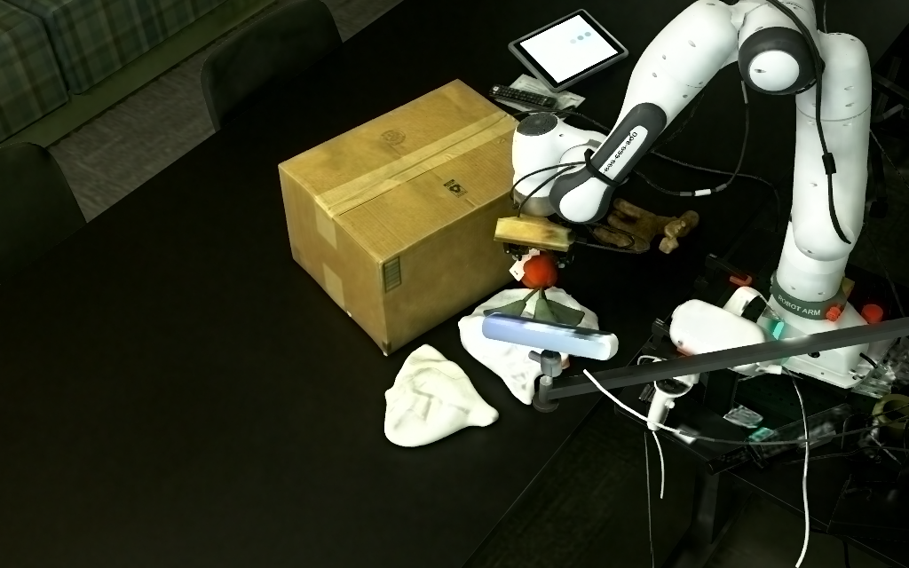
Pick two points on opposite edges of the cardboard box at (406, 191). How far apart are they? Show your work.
Physical size ≈ 43.7 cm
Opposite edges: (372, 119), (463, 309)
Size in pixels = √((463 − 372)² + (309 − 119)²) = 211 px
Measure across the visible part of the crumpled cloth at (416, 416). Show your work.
Physical size ≈ 18.9 cm
Opposite edges: (389, 440), (466, 375)
Size in pixels = √((466 − 389)² + (440 − 375)²) = 101 px
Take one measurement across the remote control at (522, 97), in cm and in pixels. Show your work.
Physical size ≈ 17.6 cm
Opposite edges: (490, 90), (556, 106)
Size in pixels = √((556 − 490)² + (106 − 90)²) = 68 px
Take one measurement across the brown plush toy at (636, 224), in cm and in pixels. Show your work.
Physical size ≈ 17.5 cm
Opposite edges: (607, 219), (687, 233)
Size in pixels = √((687 − 607)² + (233 − 219)²) = 81 px
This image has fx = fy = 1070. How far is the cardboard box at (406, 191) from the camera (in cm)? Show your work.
Depth = focal length × physical size ÷ size in pixels = 1070 × 43.7 ÷ 211 = 221.6 cm
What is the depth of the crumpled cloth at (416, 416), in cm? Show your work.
Depth = focal length × physical size ÷ size in pixels = 1070 × 18.9 ÷ 101 = 200.2 cm
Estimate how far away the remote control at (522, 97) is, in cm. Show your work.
Depth = focal length × physical size ÷ size in pixels = 1070 × 17.6 ÷ 68 = 276.9 cm
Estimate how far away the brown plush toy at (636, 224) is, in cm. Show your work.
Depth = focal length × physical size ÷ size in pixels = 1070 × 17.5 ÷ 81 = 231.2 cm
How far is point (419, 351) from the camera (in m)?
2.098
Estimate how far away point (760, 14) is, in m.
1.567
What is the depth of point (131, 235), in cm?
241.9
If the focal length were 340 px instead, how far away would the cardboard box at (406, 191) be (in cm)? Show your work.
Depth = focal length × physical size ÷ size in pixels = 340 × 43.7 ÷ 211 = 70.4 cm
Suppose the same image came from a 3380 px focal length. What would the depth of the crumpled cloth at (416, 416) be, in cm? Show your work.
Depth = focal length × physical size ÷ size in pixels = 3380 × 18.9 ÷ 101 = 632.5 cm
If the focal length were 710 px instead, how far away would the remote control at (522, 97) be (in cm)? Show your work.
Depth = focal length × physical size ÷ size in pixels = 710 × 17.6 ÷ 68 = 183.8 cm
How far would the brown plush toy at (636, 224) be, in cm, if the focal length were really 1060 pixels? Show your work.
Depth = focal length × physical size ÷ size in pixels = 1060 × 17.5 ÷ 81 = 229.0 cm
